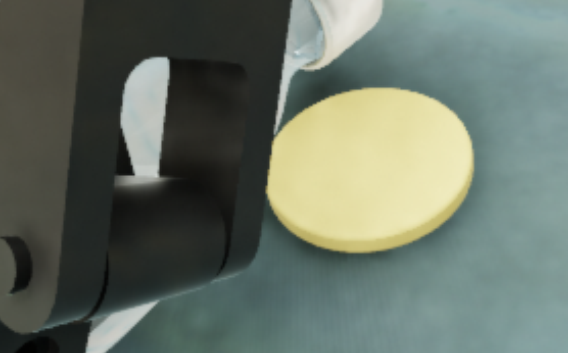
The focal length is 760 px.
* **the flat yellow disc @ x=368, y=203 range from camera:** 16.4 cm
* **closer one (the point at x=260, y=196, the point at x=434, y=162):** the point at x=260, y=196
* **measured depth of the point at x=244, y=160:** 7.7 cm
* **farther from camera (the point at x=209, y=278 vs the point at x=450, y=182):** the point at x=450, y=182
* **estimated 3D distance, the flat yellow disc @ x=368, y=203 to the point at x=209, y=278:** 8.9 cm
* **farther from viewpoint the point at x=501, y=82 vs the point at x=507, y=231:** the point at x=501, y=82
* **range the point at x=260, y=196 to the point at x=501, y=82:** 12.8 cm
